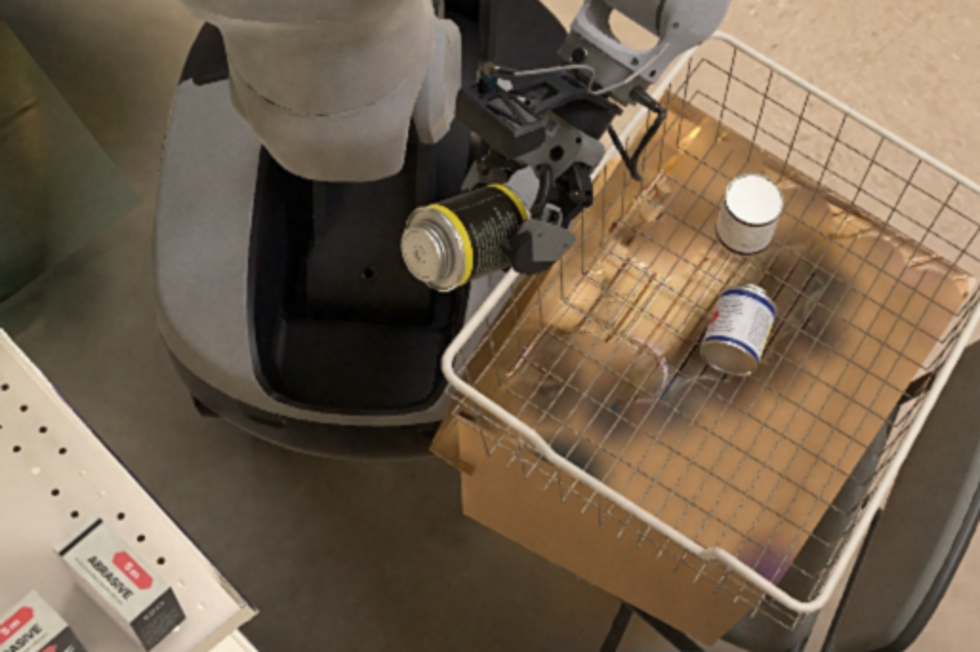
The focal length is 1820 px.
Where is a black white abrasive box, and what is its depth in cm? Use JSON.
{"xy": [130, 582], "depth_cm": 138.2}
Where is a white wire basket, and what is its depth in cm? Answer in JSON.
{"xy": [593, 485], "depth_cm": 181.8}
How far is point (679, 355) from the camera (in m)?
2.059
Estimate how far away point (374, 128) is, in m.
1.994
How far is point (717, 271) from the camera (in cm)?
211.6
